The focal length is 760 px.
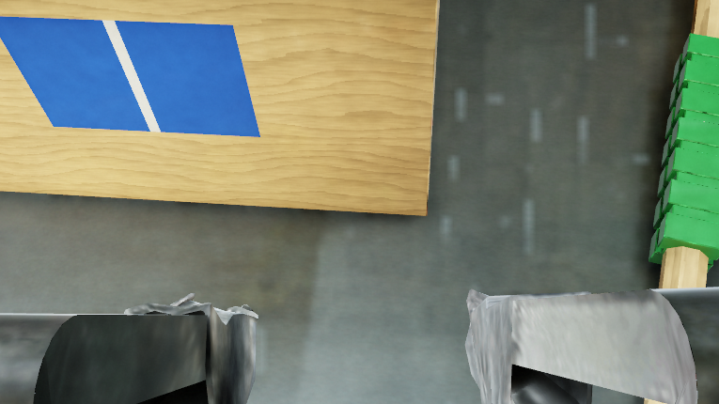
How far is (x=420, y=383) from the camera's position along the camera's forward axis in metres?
0.209

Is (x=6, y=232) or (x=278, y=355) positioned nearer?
(x=278, y=355)

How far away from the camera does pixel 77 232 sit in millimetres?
241

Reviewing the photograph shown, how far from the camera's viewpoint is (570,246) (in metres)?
0.230

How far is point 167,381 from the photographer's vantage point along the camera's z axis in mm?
96

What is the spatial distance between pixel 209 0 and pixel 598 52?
0.157 metres

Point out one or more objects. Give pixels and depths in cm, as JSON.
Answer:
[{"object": "rake", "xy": [695, 171], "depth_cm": 21.7}]

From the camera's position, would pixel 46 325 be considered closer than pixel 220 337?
Yes

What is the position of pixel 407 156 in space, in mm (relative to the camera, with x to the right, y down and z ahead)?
(13, -13, 212)

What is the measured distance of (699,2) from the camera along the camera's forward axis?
25.3cm

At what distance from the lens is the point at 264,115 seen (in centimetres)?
20.3

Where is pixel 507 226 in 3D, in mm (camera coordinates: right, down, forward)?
(46, 8, 234)

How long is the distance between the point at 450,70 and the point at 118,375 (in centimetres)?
21.0

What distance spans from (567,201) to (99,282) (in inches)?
5.73

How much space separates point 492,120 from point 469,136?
10 millimetres

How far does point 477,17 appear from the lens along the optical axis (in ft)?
0.936

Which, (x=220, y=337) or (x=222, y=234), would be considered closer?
(x=220, y=337)

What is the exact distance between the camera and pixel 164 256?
235 mm
